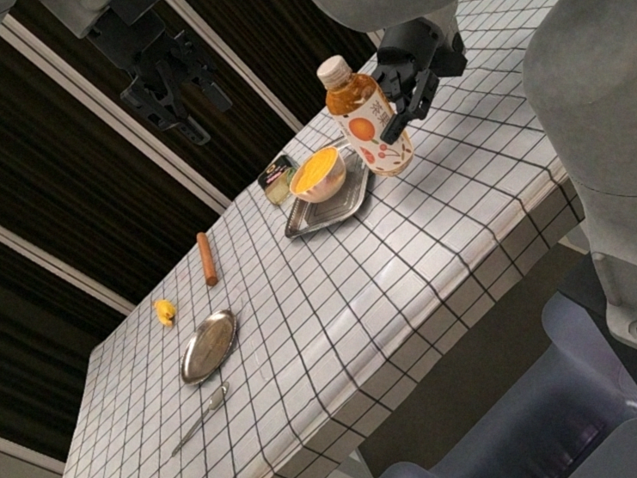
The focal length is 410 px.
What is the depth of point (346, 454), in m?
0.490
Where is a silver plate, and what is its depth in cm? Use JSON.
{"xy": [192, 364], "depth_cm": 72.3}
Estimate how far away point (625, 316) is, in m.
0.315
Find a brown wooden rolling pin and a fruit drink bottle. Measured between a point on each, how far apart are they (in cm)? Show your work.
Brown wooden rolling pin: pixel (211, 277), depth ~ 85.3 cm
Fruit drink bottle: pixel (361, 110), depth ~ 51.6 cm
Gap in the image plane ~ 37.7 cm
Depth gap = 85.3 - 51.6 = 33.7 cm
Straight-line distance = sqrt(gap in the image plane**2 + depth gap**2) = sqrt(37.7**2 + 33.7**2) = 50.6 cm
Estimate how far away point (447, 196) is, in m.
0.553
